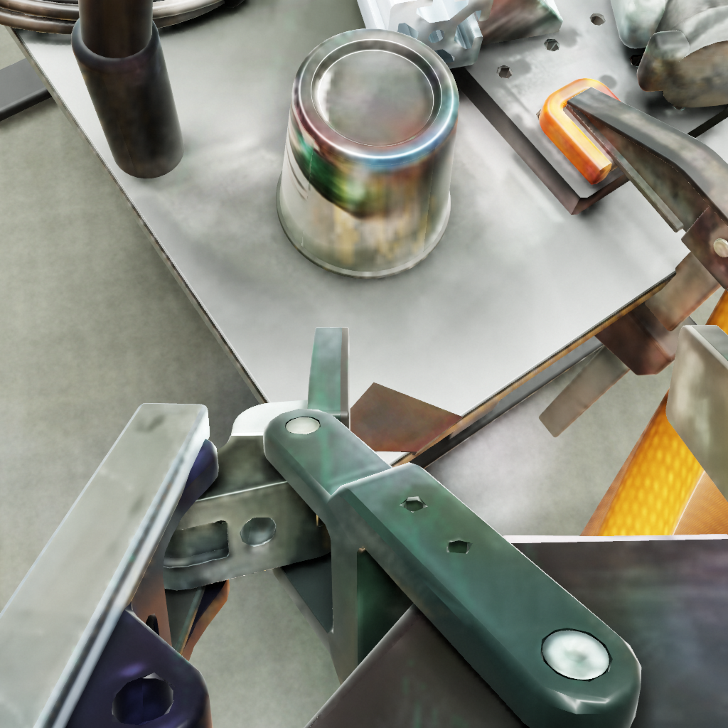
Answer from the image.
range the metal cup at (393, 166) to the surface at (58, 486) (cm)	90.8
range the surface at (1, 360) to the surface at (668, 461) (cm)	95.0
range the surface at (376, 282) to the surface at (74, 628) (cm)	23.4
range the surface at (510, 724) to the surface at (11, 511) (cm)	106.0
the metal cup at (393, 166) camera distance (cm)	24.6
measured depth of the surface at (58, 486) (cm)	103.1
